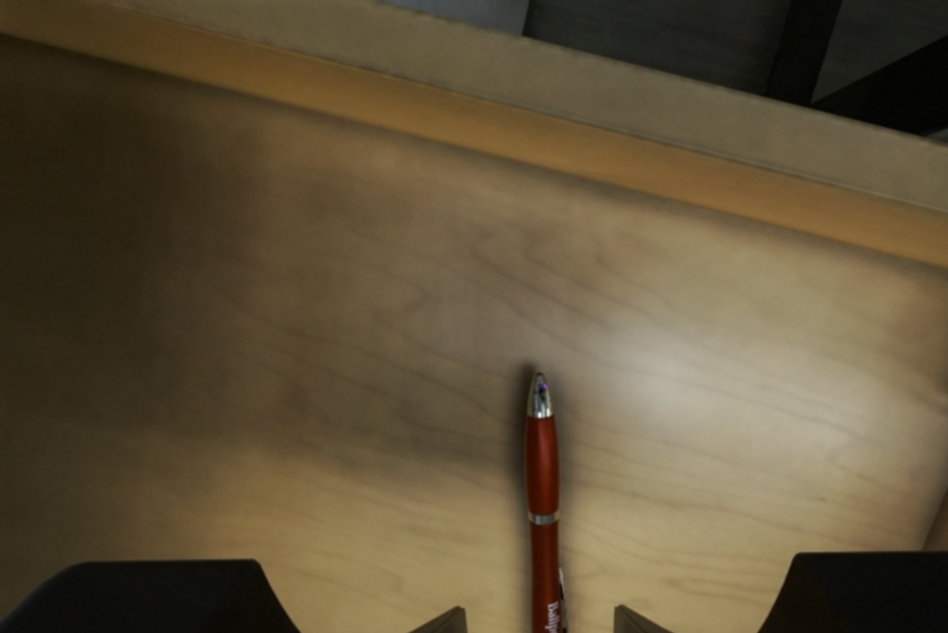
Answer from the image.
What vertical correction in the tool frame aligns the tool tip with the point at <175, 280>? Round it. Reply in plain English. Jog 8 centimetres up.
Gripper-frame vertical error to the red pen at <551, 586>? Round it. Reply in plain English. Move 4 centimetres down.
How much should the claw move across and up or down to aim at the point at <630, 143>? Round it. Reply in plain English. 2 centimetres right and 13 centimetres up.
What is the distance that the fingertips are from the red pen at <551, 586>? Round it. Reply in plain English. Something like 6 centimetres.
